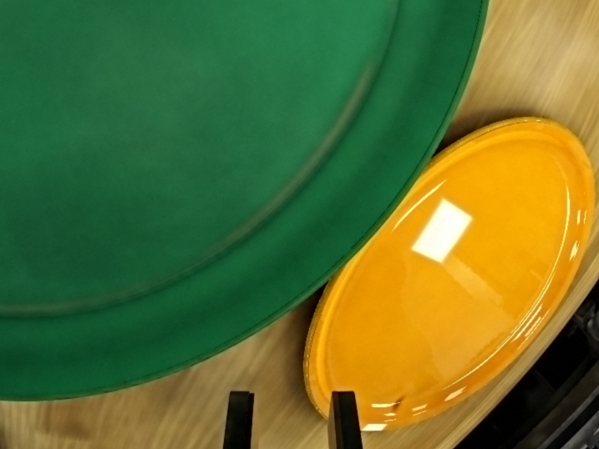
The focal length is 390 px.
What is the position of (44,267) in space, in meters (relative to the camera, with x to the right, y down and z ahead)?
(-0.060, 0.009, 0.079)

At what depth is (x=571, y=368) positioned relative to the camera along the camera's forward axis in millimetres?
701

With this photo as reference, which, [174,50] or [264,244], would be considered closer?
[174,50]

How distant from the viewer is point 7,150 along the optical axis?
0.212 feet

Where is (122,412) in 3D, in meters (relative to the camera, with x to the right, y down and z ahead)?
(-0.071, 0.074, 0.132)

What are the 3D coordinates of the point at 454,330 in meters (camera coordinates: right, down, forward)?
(0.078, 0.053, 0.182)

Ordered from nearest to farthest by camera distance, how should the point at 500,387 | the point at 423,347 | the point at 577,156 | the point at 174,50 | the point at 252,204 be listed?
the point at 174,50, the point at 252,204, the point at 577,156, the point at 423,347, the point at 500,387

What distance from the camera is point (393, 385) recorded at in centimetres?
18.6

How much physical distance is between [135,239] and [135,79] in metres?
0.036

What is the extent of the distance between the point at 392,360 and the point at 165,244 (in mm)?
127

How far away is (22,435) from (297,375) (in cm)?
12.6

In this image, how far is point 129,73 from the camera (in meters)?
0.069

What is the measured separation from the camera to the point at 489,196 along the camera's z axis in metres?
0.144

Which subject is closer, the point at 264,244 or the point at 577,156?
the point at 264,244

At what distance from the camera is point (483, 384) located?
21.5 centimetres

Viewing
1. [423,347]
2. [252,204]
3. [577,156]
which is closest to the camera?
[252,204]

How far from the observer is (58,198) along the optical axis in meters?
0.074

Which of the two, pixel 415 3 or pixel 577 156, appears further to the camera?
pixel 577 156

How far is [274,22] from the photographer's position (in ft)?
0.249

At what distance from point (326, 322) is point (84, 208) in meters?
0.092

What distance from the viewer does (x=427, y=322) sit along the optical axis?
168 mm

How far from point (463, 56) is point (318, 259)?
56 mm

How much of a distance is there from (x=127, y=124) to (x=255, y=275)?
0.046m
